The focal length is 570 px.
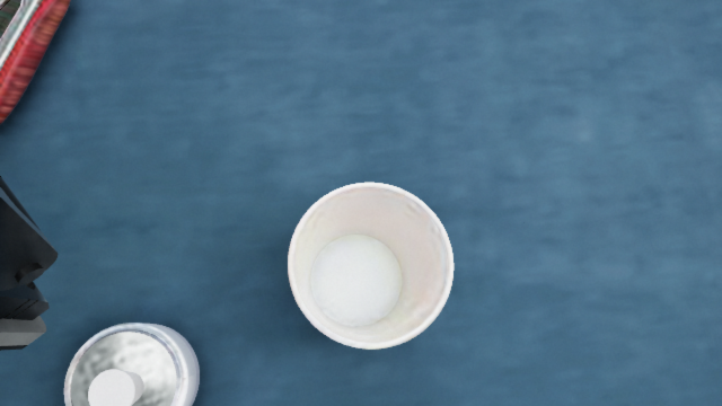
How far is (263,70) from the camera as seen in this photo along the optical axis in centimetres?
36.5

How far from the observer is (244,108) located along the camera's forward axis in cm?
35.8

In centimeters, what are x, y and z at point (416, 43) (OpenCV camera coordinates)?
(3.7, -10.6, 37.9)

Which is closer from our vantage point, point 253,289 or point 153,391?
point 153,391

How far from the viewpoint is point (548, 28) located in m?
0.390

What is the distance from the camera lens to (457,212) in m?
0.355

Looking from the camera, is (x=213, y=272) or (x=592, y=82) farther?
(x=592, y=82)

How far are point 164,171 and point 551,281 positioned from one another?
0.804 feet

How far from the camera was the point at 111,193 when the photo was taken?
1.110 feet

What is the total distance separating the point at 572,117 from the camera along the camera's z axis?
377 millimetres

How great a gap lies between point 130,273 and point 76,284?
0.030 m

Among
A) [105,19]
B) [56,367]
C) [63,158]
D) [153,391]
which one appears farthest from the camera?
[105,19]

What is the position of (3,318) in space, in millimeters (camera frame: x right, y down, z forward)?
(-84, 27, 135)

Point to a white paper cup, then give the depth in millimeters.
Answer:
(403, 268), 333 millimeters

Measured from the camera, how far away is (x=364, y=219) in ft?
1.019

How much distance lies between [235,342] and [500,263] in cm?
16.5

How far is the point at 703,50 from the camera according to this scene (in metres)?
0.397

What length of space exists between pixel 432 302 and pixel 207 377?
0.466 feet
